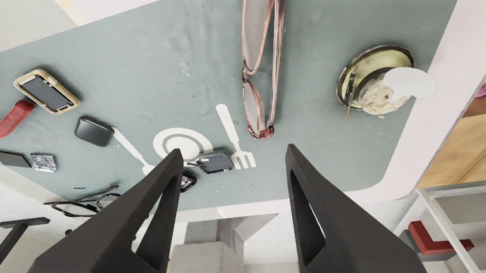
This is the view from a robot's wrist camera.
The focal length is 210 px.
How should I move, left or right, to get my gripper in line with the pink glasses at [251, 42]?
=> I'm going with right.
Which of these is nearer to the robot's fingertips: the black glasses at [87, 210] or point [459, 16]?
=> Point [459, 16], it's closer.
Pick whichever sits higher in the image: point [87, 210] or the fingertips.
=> The fingertips are higher in the image.
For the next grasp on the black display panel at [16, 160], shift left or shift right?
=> Left!
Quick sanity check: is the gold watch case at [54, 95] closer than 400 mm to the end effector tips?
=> Yes
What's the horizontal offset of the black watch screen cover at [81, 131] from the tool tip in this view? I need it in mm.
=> Around 175 mm to the left.
